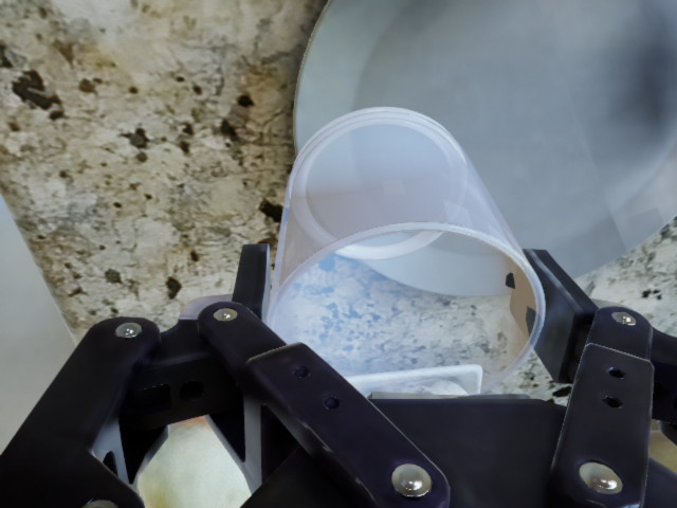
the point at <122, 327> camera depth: 11 centimeters
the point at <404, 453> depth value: 8 centimeters
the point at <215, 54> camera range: 26 centimeters
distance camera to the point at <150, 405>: 11 centimeters
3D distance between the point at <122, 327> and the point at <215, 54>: 18 centimeters
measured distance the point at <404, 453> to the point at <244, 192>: 24 centimeters
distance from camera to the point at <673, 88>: 27 centimeters
